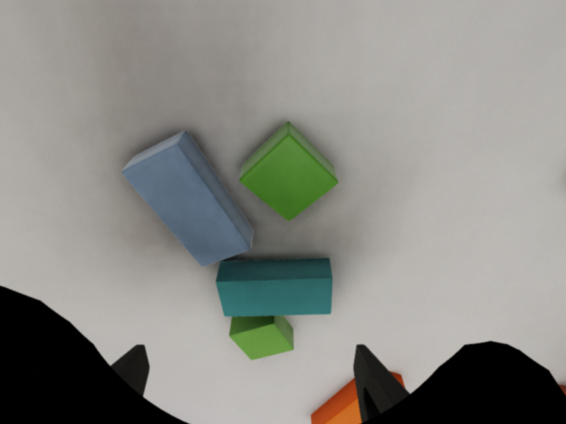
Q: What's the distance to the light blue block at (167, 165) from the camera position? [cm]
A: 12.6 cm.
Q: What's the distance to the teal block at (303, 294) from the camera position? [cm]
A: 16.8 cm.
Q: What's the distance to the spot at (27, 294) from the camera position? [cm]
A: 19.3 cm.
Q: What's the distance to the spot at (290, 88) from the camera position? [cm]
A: 12.4 cm.
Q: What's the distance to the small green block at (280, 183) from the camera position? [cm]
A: 13.1 cm.
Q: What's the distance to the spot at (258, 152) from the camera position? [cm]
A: 13.4 cm.
